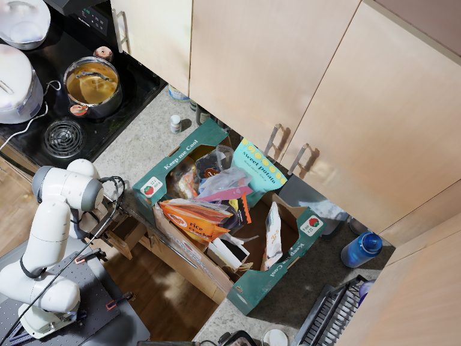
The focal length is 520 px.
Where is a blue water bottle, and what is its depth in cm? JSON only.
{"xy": [355, 250], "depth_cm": 195.3}
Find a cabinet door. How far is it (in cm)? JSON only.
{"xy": [347, 137], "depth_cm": 126.3}
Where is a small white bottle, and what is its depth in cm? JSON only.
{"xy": [174, 122], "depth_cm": 217.1}
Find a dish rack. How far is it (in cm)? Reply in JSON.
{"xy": [337, 291], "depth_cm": 191.2}
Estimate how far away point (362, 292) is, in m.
1.721
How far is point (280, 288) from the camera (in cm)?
207.1
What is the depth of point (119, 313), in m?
1.976
